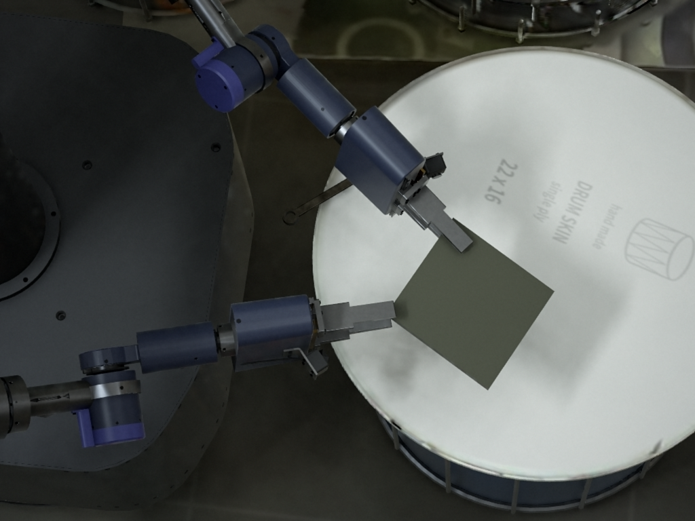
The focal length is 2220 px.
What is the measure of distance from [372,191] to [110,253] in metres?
0.388

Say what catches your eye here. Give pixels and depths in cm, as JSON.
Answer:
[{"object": "metal wrench", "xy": [335, 190], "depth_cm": 266.8}]

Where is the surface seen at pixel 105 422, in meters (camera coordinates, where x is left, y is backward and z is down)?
(0.261, -2.394, 0.175)

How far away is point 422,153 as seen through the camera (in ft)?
8.825

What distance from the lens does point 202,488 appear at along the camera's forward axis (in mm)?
3060

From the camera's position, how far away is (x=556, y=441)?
2.569 m

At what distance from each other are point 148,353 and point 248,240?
59.1 cm

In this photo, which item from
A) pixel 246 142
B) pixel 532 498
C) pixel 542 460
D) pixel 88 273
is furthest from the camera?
pixel 246 142

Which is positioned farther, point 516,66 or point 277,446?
point 277,446

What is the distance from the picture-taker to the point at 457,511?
9.952ft

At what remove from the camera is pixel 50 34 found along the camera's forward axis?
2.818 metres

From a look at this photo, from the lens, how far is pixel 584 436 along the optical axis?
2.571 meters

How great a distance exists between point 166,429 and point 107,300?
0.176 meters

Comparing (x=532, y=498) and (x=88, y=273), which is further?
(x=532, y=498)

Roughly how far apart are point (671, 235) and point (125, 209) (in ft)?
2.197

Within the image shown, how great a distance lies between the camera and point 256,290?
10.283 ft

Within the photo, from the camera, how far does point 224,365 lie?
2896 millimetres

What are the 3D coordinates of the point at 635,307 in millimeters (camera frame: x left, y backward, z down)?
(-341, -2622, 56)
